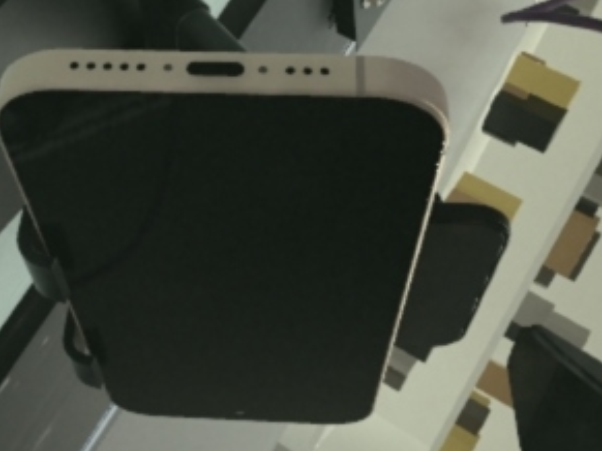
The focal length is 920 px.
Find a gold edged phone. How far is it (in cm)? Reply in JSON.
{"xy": [259, 298], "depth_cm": 18.9}
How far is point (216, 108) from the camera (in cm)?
13.6
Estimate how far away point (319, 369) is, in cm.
21.9
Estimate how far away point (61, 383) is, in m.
0.351
